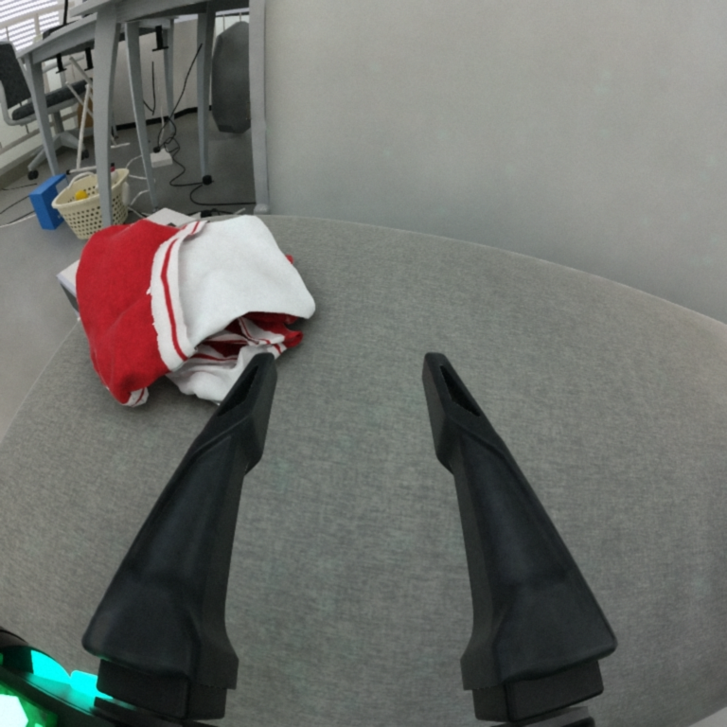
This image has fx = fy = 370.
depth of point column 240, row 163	141 cm
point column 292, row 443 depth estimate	21 cm
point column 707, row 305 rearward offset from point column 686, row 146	18 cm
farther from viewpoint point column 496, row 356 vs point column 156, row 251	point column 496, row 356
